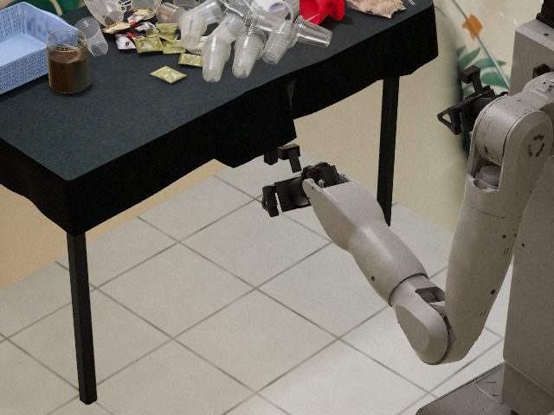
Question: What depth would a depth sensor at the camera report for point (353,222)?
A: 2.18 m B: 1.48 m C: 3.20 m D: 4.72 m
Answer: C

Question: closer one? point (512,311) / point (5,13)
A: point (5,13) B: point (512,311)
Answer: B

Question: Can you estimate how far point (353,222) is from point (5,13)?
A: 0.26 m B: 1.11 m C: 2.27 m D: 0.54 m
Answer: B

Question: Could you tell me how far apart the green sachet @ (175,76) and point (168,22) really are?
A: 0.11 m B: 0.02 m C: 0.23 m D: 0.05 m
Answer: C

